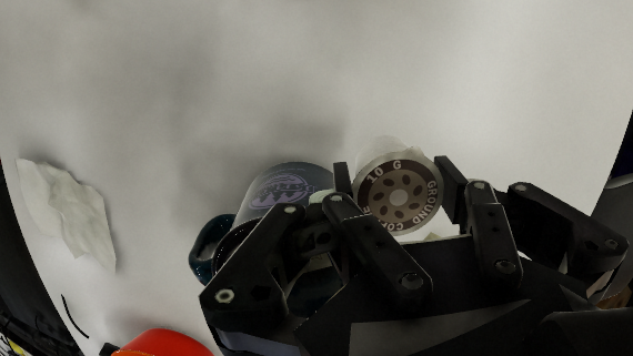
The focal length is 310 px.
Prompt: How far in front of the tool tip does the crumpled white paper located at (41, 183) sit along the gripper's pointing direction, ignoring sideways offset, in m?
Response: 0.065 meters

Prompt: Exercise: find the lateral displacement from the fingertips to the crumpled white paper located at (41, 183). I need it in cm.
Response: Left by 35.8 centimeters

